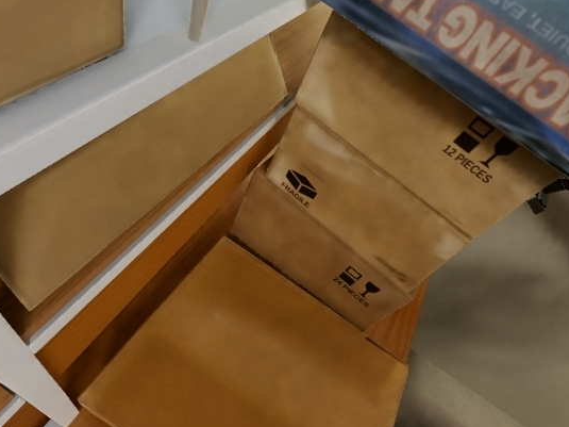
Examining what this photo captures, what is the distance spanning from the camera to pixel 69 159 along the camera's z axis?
0.940ft

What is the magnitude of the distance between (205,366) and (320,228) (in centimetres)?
28.4

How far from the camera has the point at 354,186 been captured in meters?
0.521

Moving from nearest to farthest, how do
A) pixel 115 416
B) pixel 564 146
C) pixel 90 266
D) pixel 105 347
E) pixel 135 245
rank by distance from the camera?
pixel 564 146
pixel 90 266
pixel 135 245
pixel 115 416
pixel 105 347

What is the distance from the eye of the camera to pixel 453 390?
188.8 cm

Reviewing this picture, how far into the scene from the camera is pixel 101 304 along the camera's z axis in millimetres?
445

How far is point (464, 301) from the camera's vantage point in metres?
1.510

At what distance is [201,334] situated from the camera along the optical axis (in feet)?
2.063

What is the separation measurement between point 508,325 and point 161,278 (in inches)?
54.84

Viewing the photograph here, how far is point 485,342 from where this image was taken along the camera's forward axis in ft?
5.297

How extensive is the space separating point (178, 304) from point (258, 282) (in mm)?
148

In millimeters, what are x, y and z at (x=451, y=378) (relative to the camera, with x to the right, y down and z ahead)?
(882, 847, 1918)

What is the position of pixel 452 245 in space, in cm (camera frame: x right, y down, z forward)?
(23.0, 4.0, 48.4)

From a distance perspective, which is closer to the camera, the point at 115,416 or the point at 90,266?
the point at 90,266

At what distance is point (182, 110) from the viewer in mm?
373

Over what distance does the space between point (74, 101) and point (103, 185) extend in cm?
13.3

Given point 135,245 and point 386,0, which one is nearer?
point 386,0

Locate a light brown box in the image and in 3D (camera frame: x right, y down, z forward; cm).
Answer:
[367, 197], at (12.3, -2.6, 51.9)
